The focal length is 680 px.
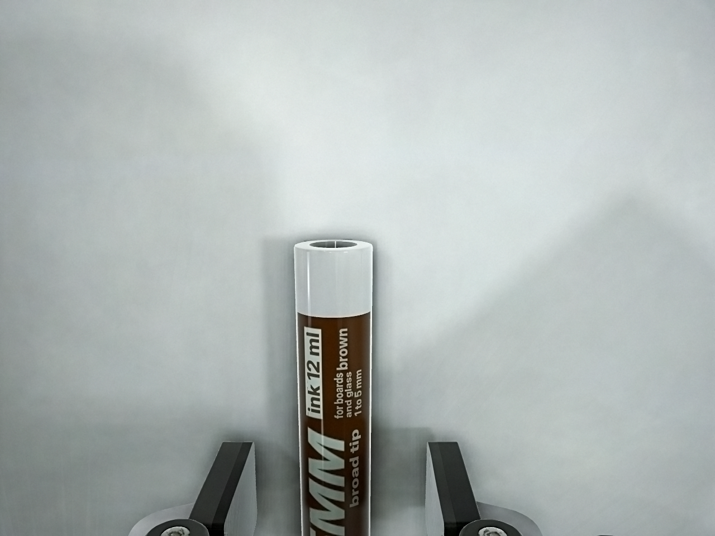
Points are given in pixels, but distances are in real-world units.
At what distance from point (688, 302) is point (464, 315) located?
2.18 inches

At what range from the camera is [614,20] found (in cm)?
15.7

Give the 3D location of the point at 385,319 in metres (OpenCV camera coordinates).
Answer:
(0.007, 0.013, 0.169)

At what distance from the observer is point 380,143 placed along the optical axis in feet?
0.530

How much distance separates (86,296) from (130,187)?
0.029 meters

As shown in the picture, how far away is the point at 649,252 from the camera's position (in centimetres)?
16.6

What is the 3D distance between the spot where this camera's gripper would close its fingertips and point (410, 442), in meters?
0.020

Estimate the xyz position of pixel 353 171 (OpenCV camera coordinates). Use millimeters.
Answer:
(-1, -23, 163)

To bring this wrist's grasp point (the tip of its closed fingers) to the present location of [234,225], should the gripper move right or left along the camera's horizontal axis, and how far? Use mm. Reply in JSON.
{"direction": "left", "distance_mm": 25}

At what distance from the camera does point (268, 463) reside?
0.176 m

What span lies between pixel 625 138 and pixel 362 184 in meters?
0.063

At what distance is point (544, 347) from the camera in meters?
0.170

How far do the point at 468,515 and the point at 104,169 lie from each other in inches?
4.45

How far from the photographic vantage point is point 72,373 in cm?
17.1

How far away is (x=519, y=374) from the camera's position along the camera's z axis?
17.2cm

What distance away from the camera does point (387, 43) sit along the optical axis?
157 millimetres

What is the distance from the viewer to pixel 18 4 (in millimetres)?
156

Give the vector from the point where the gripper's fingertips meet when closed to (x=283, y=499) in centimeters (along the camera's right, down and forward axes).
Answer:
(-1.5, 0.8, 0.6)

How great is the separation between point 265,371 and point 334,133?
2.41 inches

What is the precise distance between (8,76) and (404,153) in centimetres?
9.4

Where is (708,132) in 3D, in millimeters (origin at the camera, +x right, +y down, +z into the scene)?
(83, -32, 161)
